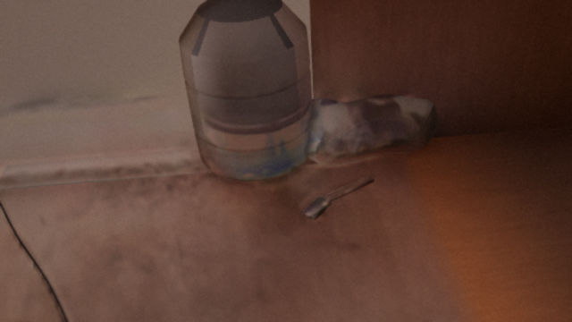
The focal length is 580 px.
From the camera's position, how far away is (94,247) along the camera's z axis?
1.034m

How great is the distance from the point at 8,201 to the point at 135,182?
9.96 inches

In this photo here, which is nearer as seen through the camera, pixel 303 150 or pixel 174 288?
pixel 174 288

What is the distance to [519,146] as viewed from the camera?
121.0 cm

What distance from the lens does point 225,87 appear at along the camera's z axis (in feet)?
3.414

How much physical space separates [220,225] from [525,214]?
21.71 inches

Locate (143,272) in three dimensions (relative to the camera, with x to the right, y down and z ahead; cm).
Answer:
(-24.1, 18.8, 97.5)

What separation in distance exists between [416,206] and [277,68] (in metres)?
0.361

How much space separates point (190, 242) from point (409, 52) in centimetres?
56.1

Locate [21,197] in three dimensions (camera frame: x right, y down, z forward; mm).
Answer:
(-537, 74, 1171)

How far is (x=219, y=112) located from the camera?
107.7 cm

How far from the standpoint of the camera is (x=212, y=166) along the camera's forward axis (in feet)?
3.872

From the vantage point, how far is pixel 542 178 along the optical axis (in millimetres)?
1115

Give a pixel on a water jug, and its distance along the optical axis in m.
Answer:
[242,80], 1.029 m

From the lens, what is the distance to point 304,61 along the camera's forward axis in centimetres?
109.0

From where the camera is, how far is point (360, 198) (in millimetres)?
1101

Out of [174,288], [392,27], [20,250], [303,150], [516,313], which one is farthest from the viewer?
[303,150]

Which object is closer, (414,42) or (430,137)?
(414,42)
